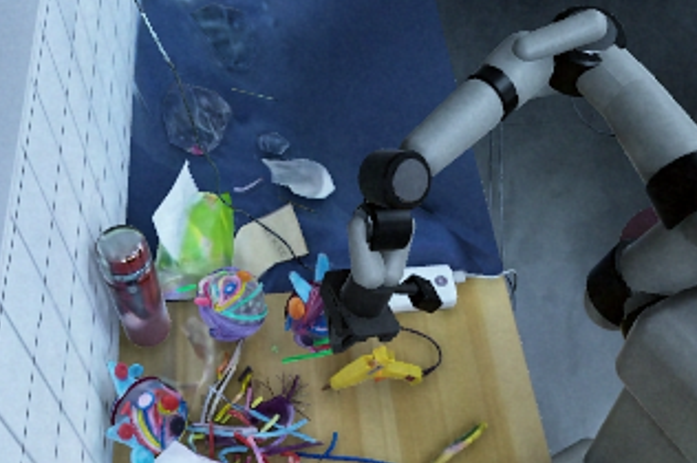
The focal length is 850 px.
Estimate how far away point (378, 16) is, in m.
1.733
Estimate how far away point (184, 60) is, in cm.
165.6
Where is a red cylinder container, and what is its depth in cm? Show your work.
Position in the image: (133, 296)
Endpoints: (119, 315), (162, 298)
Apparent span = √((162 - 119)² + (315 - 298)²) = 46 px
Physical span ≈ 6.5 cm
Depth = focal length · physical span / apparent span = 850 · 6.5 / 46 = 120.1 cm
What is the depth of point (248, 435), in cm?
118.1
